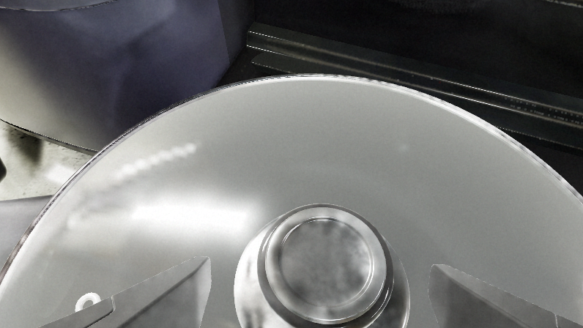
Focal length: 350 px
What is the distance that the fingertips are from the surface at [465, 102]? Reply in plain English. My estimate: 25.6 centimetres.
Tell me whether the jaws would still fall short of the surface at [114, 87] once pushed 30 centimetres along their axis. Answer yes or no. No
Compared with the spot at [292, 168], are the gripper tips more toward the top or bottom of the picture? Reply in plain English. The gripper tips are nearer the bottom of the picture than the spot at [292, 168].
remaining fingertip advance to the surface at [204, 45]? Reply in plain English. The surface at [204, 45]: 19.8 centimetres.
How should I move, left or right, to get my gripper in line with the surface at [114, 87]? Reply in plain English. I'm going with left.
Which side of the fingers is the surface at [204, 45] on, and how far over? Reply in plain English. 8.4 centimetres to the left or so.
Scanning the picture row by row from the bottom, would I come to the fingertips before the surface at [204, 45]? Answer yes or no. Yes.
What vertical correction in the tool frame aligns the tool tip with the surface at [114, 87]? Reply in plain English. 5.7 centimetres up in the tool frame.
